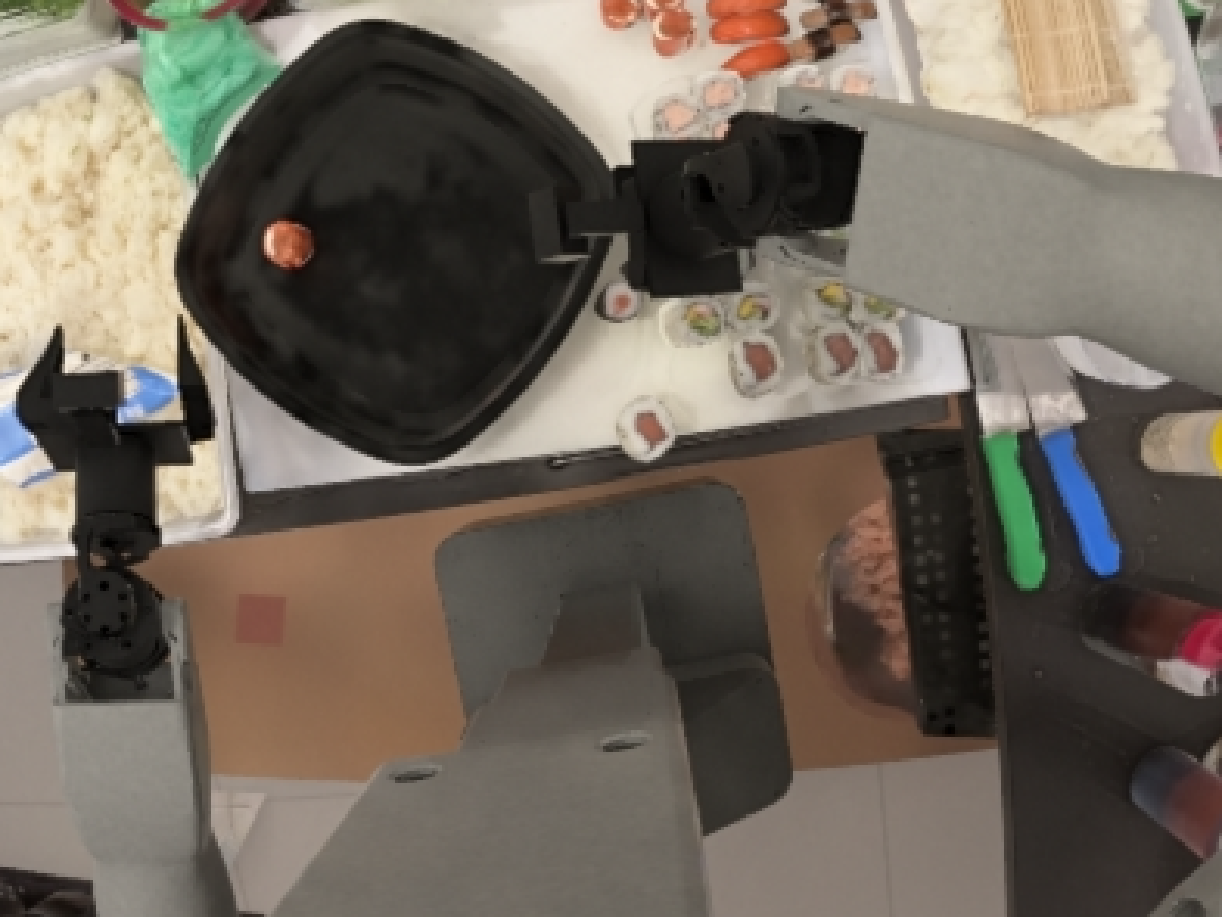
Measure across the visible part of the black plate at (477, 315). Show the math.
Actual span ≈ 31.2 cm
Edge pixels: (277, 405), (512, 75)
Apparent span = √((512 - 277)² + (405 - 75)²) = 405 px
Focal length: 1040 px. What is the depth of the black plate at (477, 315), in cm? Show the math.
Distance from the camera = focal length · actual span / apparent span = 1040 · 31.2 / 405 = 80.1 cm
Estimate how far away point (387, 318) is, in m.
0.83
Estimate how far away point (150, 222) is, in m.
0.87
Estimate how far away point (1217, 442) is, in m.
0.67
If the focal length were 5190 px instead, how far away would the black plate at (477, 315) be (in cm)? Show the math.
Distance from the camera = focal length · actual span / apparent span = 5190 · 31.2 / 405 = 399.8 cm
